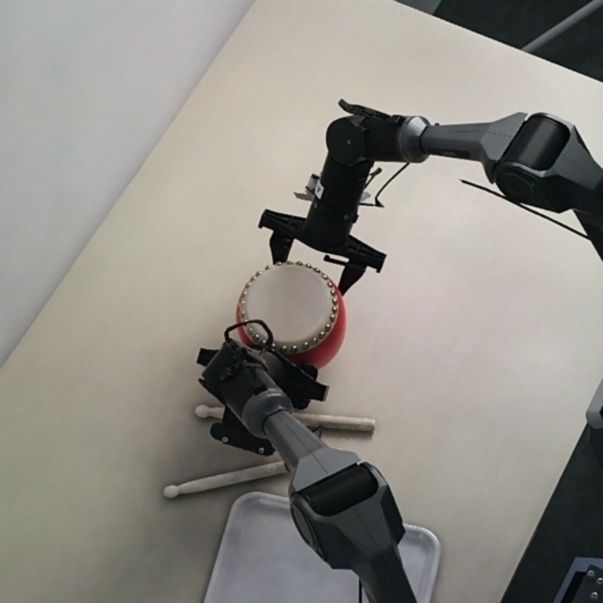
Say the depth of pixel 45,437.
8.2 ft.
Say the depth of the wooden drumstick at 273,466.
8.0 ft.
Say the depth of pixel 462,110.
9.1 ft.
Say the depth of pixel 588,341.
8.4 ft.
